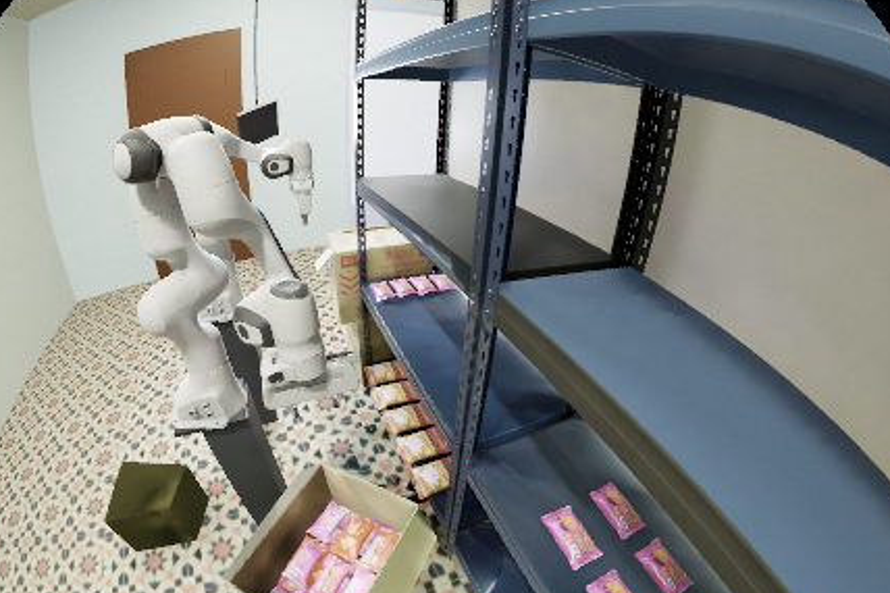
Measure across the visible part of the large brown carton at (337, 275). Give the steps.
True size ≈ 38.2 cm
Opposite edges: (335, 233), (341, 324)
Size in pixels = √((341 - 335)² + (324 - 233)²) = 91 px
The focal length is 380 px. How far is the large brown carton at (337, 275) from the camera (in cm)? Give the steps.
Depth = focal length · true size / size in pixels = 380 · 38.2 / 91 = 159.5 cm
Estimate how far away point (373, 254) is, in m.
1.462
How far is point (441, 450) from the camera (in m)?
1.330
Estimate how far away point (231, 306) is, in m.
1.228
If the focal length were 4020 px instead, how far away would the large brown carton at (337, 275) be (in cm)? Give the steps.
Depth = focal length · true size / size in pixels = 4020 · 38.2 / 91 = 1687.5 cm
